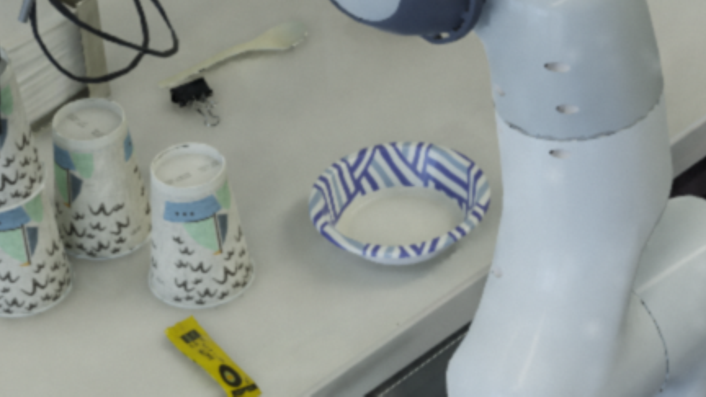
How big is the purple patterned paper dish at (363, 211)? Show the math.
Real size ≈ 15.0 cm
Edge pixels: (309, 203), (489, 203)
Size in pixels = 489 − 309 = 180 px
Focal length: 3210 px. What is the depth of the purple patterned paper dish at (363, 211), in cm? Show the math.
Distance from the camera = focal length × real size ÷ size in pixels = 3210 × 15.0 ÷ 180 = 267.5 cm
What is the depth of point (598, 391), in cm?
209.8
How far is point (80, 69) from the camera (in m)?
2.848
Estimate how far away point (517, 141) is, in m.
2.053
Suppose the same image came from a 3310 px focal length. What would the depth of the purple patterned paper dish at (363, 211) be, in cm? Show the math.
Distance from the camera = focal length × real size ÷ size in pixels = 3310 × 15.0 ÷ 180 = 275.8 cm
